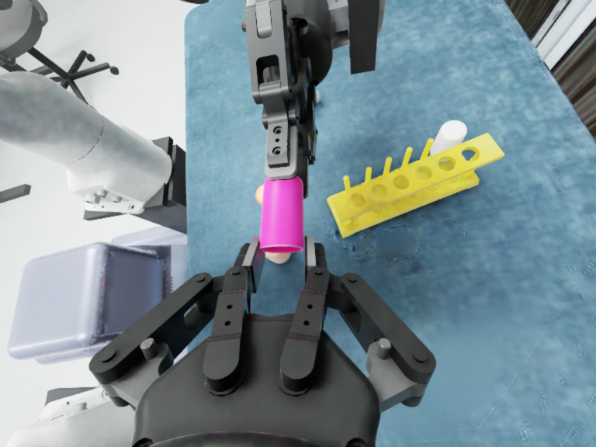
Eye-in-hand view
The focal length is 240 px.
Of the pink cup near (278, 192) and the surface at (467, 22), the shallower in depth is the pink cup near (278, 192).
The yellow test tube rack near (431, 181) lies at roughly 31.4 cm from the camera.
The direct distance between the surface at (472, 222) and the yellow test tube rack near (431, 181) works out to 12.2 cm.
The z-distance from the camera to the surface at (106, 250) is 51.7 cm.
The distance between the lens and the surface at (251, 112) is 54.3 cm.
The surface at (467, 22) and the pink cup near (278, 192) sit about 60.7 cm from each other.
